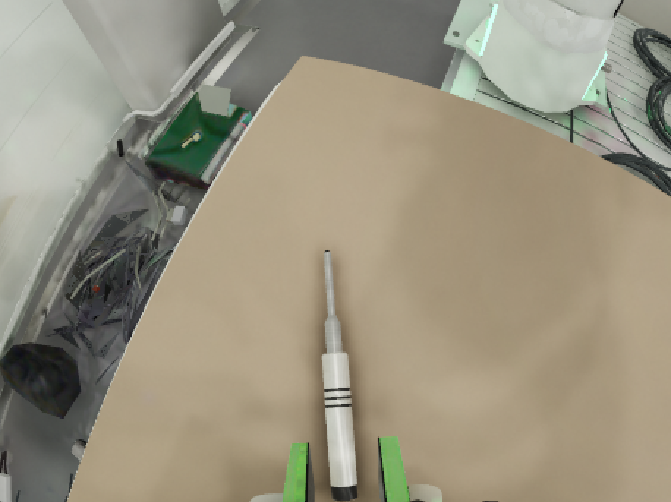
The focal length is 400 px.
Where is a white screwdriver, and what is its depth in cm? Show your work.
Pixel: (340, 403)
Edges: (327, 250), (345, 500)
Size in pixels = √((345 − 327)² + (500 − 250)²) = 251 px
True size ≈ 13.0 cm
Depth = focal length × true size ÷ size in pixels = 400 × 13.0 ÷ 251 = 20.7 cm
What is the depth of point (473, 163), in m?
0.240
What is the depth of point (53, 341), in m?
1.160
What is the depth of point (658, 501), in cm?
16.9
